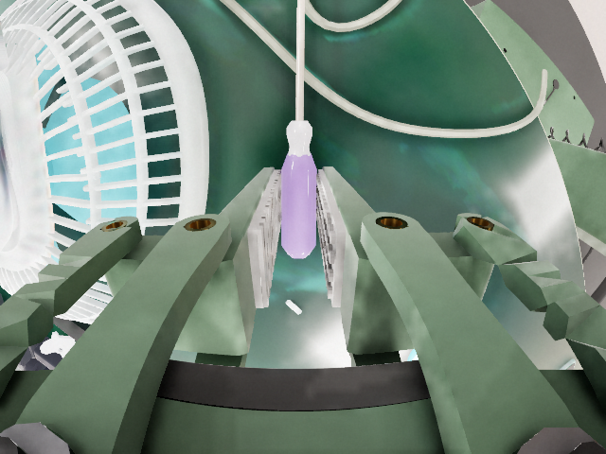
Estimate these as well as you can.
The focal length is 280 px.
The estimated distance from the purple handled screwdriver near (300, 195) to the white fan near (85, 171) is 89 mm.
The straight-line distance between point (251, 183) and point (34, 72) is 106 mm.
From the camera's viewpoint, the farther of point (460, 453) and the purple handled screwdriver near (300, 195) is the purple handled screwdriver near (300, 195).
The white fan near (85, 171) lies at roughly 82 mm from the camera.
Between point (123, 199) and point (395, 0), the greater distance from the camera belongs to point (123, 199).
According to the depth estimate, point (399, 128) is 124 mm from the camera.
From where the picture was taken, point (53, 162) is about 102 mm away.
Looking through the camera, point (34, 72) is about 61 mm away.
